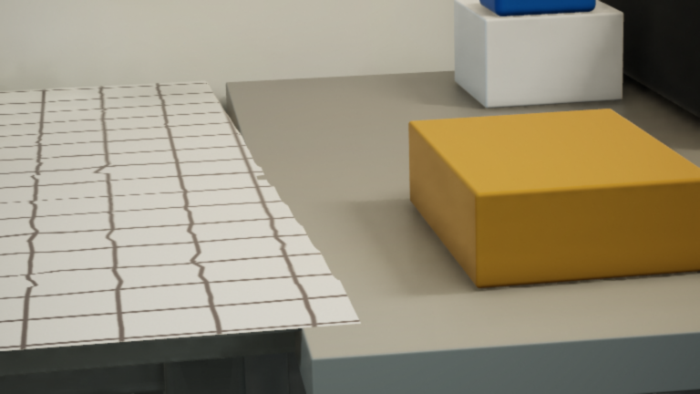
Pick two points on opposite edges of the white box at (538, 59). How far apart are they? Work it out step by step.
Actual size ~ 7.1 cm
Endpoints: (538, 14), (538, 105)
Apparent size = 105 - 14 = 91 px
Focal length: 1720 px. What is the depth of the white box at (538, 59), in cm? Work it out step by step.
Distance from the camera = focal length * actual size / apparent size = 1720 * 7.1 / 91 = 134.2 cm
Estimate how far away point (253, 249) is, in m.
0.985
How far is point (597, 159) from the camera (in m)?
0.953
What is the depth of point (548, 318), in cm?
85.7
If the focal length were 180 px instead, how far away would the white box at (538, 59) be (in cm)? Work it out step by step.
Distance from the camera = focal length * actual size / apparent size = 180 * 7.1 / 91 = 14.0 cm
